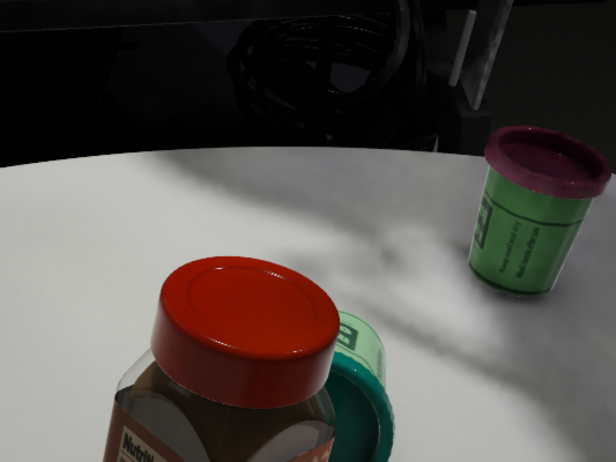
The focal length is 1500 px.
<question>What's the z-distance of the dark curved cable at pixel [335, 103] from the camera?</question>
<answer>approximately 804 mm</answer>
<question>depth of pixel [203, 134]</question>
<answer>approximately 1209 mm</answer>
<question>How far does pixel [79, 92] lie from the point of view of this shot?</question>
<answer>approximately 760 mm</answer>
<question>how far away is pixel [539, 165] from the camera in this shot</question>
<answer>approximately 602 mm</answer>
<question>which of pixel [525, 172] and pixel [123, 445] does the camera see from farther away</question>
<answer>pixel [525, 172]</answer>
